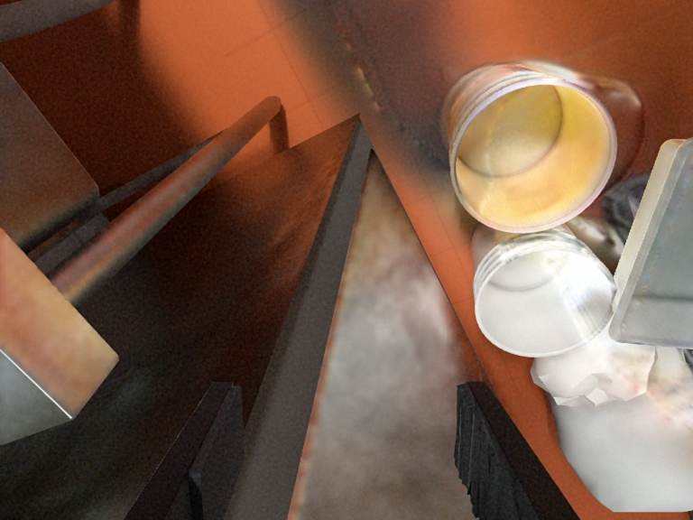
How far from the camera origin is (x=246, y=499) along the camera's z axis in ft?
0.835

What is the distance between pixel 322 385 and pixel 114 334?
271 millimetres

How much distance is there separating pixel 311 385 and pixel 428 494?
0.227m

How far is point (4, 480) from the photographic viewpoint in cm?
35.3

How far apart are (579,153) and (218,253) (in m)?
0.664

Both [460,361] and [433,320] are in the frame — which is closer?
[433,320]

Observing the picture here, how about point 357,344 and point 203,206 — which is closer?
point 357,344

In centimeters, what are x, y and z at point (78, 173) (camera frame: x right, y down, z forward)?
(-24.8, -8.0, 44.1)

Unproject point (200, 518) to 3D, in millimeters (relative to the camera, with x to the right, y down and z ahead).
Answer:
(-36, 63, 116)

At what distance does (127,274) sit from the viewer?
0.719m

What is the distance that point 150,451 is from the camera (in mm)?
291

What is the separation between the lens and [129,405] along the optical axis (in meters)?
0.356

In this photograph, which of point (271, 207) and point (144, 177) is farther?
point (144, 177)

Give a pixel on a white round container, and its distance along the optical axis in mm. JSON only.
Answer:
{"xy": [522, 287], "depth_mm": 1150}

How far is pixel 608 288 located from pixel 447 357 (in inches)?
13.62

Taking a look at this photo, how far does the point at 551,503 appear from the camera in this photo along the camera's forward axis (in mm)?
103

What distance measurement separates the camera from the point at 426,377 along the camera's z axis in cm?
65.3

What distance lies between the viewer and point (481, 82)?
86.4 centimetres
